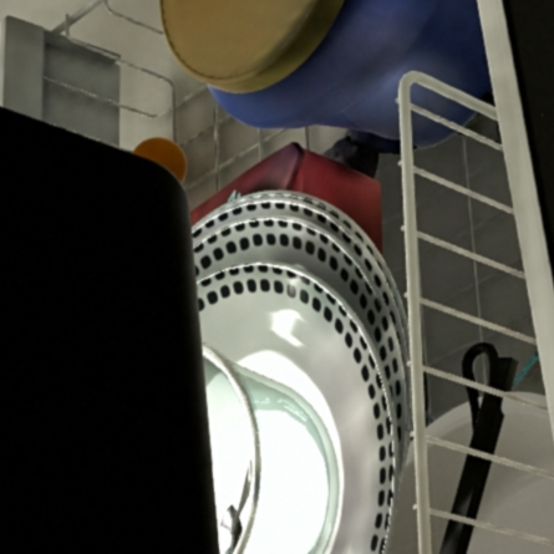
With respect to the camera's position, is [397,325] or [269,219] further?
[269,219]

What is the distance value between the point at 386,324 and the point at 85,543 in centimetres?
44.6

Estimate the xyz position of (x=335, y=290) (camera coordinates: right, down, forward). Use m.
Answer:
(0.033, 0.008, 1.171)

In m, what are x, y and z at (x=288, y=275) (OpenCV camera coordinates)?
(0.006, -0.001, 1.166)

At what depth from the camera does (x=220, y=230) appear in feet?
4.074

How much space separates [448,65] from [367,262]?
0.126 metres

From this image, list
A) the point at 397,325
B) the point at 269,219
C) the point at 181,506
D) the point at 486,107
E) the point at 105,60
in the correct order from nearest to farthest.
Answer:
the point at 181,506 < the point at 486,107 < the point at 397,325 < the point at 269,219 < the point at 105,60

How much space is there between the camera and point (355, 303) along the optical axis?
1154 mm

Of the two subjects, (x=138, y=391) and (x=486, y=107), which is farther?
(x=486, y=107)

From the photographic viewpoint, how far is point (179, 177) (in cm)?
143.2

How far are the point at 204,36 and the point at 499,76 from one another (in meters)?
0.239

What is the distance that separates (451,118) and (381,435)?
8.68 inches

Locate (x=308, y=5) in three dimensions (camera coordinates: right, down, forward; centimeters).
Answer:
(1.7, -14.7, 113.5)

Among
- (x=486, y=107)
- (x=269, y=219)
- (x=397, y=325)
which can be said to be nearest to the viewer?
(x=486, y=107)

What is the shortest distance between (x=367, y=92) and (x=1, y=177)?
460 mm

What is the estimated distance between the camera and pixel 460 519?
944 millimetres

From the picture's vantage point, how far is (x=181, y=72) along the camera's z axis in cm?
149.9

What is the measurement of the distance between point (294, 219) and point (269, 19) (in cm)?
11.7

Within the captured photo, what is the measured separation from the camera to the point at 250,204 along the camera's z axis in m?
1.234

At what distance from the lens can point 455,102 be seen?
1.212m

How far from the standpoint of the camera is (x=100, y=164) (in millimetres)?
786

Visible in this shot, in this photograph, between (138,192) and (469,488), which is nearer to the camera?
(138,192)

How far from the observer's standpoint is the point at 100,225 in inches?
30.40
